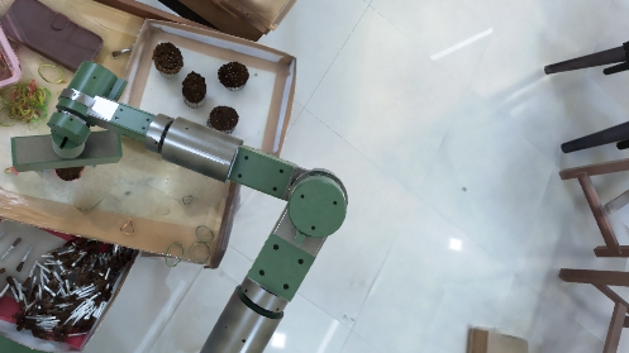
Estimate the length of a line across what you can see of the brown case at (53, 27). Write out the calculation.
Real size ≈ 9.5 cm
Opposite edges: (39, 54), (61, 13)
Size in pixels = √((61 − 39)² + (54 − 13)²) = 47 px
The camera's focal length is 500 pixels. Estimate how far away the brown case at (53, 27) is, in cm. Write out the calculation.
Distance = focal length × real size / size in pixels = 500 × 9.5 / 47 = 101.1 cm
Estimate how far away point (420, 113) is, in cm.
224.2
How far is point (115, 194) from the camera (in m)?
0.969
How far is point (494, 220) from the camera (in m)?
2.267
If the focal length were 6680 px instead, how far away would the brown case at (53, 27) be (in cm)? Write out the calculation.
Distance = focal length × real size / size in pixels = 6680 × 9.5 / 47 = 1350.2 cm
